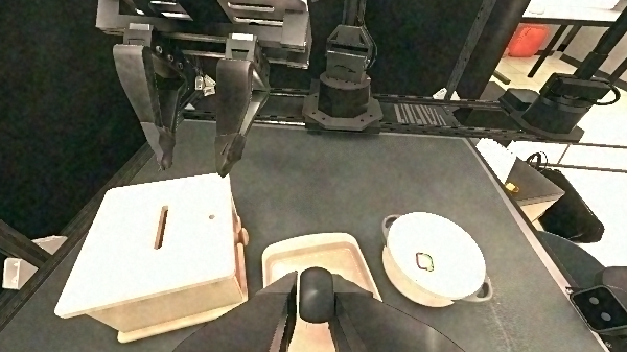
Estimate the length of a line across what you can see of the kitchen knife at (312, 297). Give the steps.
Real size ≈ 1.2 cm
Opposite edges: (298, 297), (334, 297)
Apparent size = 334 - 298 = 36 px
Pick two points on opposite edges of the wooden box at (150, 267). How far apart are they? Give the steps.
Real size ≈ 18.0 cm
Opposite edges: (138, 185), (160, 333)
Apparent size = sqrt((160 - 138)^2 + (333 - 185)^2) = 150 px
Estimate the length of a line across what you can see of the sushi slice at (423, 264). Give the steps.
Real size ≈ 4.2 cm
Opposite edges: (423, 249), (423, 280)
Apparent size = 280 - 249 = 31 px
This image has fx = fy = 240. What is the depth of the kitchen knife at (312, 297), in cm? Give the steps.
Depth = focal length * real size / apparent size = 240 * 1.2 / 36 = 8.0 cm
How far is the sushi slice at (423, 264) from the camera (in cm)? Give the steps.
Depth = focal length * real size / apparent size = 240 * 4.2 / 31 = 32.5 cm
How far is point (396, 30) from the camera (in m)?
0.644
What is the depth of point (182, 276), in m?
0.225
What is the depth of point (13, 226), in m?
0.305
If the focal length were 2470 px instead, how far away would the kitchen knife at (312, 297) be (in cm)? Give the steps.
Depth = focal length * real size / apparent size = 2470 * 1.2 / 36 = 82.3 cm
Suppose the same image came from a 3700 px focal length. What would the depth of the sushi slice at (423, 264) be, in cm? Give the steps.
Depth = focal length * real size / apparent size = 3700 * 4.2 / 31 = 501.3 cm
